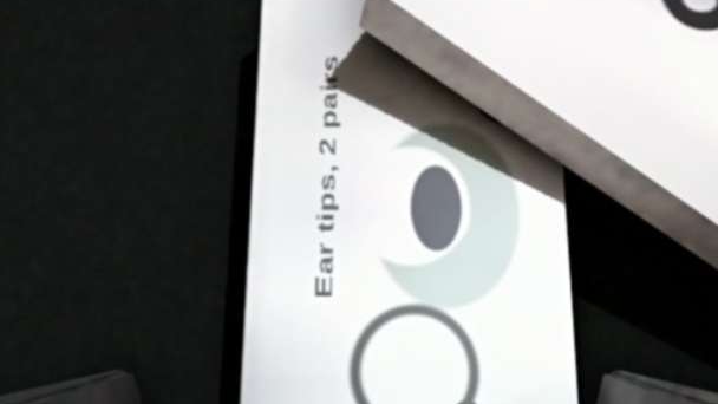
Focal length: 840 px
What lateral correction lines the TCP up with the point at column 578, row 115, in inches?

Estimate: 1.2 in right.

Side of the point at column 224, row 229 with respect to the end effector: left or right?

I'm going with left.

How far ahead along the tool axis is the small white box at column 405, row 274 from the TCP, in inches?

Looks like 0.5 in.

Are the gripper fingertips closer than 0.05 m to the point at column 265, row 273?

Yes.

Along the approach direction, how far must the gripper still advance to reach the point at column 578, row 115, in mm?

Still 21 mm.

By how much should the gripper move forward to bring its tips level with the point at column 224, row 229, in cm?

3.2 cm or so.

